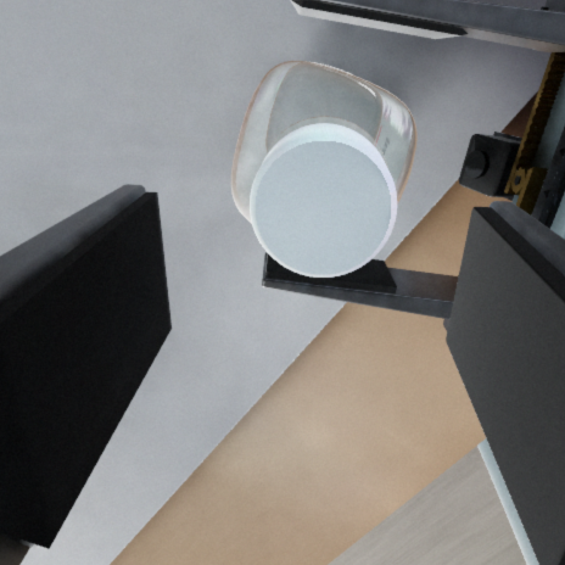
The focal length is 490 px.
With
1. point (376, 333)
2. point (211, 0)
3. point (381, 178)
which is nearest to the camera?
point (381, 178)

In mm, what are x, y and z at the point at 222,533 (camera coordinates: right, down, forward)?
(-61, 254, 479)

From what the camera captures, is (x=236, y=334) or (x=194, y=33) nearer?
(x=194, y=33)

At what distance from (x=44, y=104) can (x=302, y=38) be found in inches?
6.30

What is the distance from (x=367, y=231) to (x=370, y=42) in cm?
19.8

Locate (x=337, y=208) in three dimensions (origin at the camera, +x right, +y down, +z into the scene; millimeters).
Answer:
(14, -18, 122)

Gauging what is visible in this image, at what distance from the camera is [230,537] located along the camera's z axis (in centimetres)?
48.1

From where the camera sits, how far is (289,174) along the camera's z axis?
0.119 meters

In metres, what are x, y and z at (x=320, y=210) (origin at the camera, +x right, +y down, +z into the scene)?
(0.010, -0.018, 0.122)

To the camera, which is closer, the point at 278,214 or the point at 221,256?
the point at 278,214

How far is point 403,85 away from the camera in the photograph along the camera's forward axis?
0.285 metres

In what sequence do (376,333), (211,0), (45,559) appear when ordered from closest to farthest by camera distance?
(211,0) → (376,333) → (45,559)

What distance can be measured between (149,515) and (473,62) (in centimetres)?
44.9

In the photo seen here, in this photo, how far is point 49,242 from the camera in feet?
0.202

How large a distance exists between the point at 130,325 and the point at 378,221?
0.069 meters

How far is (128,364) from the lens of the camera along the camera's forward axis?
3.03 inches

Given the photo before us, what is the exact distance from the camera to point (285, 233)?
125 millimetres

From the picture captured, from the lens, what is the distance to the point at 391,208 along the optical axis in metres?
0.120

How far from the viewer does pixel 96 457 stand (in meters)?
0.067

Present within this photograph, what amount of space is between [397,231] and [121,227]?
0.268 metres

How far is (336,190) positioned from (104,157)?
0.787 ft

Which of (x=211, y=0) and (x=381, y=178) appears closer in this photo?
(x=381, y=178)

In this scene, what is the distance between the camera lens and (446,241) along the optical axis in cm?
33.8
